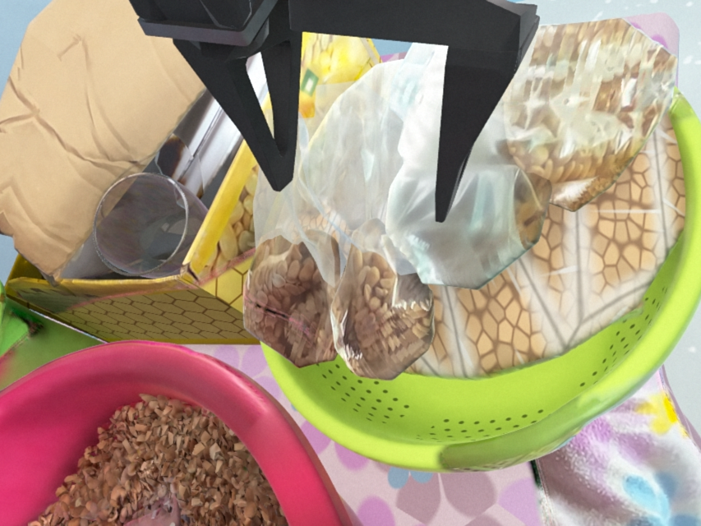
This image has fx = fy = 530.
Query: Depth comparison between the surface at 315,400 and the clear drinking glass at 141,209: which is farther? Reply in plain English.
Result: I think the clear drinking glass at 141,209.
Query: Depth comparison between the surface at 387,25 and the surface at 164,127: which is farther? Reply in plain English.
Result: I think the surface at 164,127.
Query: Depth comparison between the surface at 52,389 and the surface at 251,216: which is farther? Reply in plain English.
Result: I think the surface at 251,216.
